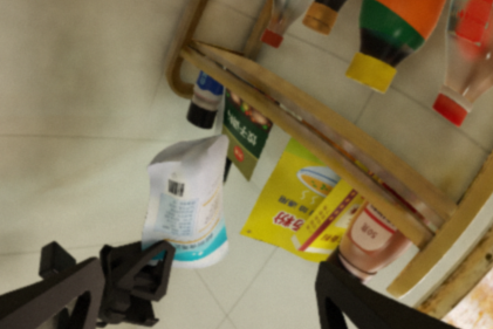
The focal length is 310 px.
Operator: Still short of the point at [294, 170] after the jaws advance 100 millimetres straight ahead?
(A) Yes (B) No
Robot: A
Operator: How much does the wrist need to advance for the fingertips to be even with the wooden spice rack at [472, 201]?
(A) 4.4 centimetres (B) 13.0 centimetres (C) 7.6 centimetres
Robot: A
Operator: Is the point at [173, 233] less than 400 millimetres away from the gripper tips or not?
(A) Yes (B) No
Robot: A
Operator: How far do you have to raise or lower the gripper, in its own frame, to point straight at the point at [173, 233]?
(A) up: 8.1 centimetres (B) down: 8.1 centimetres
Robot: B
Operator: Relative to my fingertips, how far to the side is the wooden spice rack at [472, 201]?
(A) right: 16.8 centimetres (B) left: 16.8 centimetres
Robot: A
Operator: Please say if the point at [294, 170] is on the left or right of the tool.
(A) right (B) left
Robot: A
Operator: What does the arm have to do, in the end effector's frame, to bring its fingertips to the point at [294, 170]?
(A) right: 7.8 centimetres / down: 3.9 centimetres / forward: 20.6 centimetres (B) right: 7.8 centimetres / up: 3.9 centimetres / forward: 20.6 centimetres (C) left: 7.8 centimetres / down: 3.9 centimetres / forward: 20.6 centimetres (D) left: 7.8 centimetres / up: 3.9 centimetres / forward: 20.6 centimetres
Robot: A
